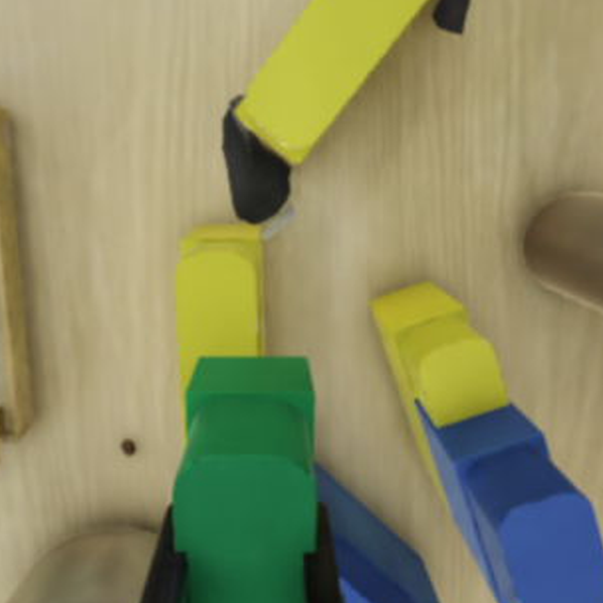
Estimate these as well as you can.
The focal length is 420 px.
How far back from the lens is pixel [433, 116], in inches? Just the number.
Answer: 7.2
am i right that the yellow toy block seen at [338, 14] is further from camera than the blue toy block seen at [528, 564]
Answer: No.
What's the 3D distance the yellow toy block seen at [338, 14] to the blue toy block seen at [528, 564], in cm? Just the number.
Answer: 17.2
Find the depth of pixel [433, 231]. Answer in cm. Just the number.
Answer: 20.3
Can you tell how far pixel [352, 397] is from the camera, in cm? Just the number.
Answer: 23.0
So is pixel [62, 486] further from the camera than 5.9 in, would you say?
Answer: Yes.
